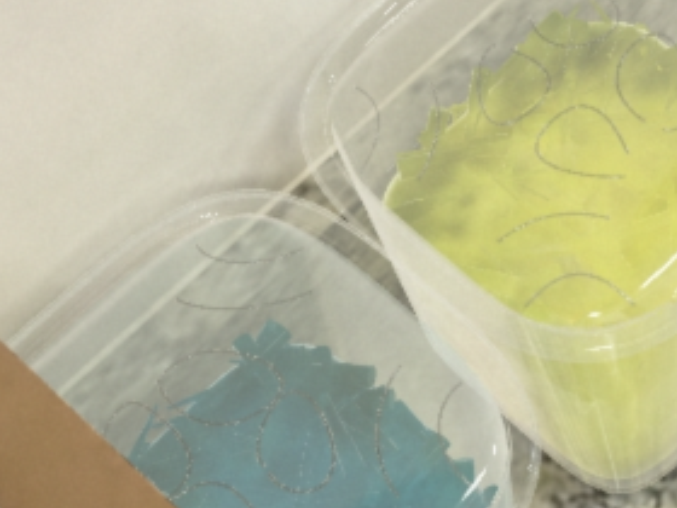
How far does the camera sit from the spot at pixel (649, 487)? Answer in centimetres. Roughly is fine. Roughly 65 cm from the viewpoint.
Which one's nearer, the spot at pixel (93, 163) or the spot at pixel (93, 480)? The spot at pixel (93, 480) is nearer the lens.
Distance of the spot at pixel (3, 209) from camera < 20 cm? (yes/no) No
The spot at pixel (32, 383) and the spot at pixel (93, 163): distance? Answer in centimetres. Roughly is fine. Looks like 9 cm.
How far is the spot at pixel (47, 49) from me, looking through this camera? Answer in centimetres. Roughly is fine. I'd estimate 53 cm.
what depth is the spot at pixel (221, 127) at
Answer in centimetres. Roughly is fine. Around 60 cm.
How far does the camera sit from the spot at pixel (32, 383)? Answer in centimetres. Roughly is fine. Depth: 50 cm.
